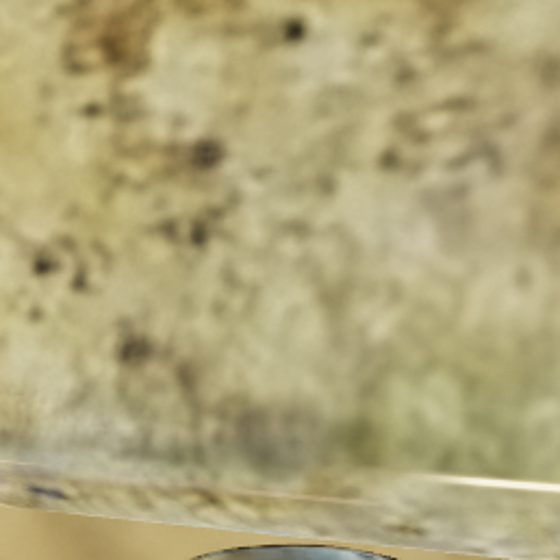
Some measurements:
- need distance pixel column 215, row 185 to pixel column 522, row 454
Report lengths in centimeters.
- about 5.0 cm
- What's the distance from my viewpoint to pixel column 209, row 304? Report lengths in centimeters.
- about 15.2 cm
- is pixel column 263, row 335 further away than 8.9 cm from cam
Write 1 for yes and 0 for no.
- 1
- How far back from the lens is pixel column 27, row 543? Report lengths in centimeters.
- about 31.2 cm
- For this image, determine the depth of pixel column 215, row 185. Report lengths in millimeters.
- about 152 mm
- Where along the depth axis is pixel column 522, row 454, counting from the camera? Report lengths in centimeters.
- about 14.2 cm
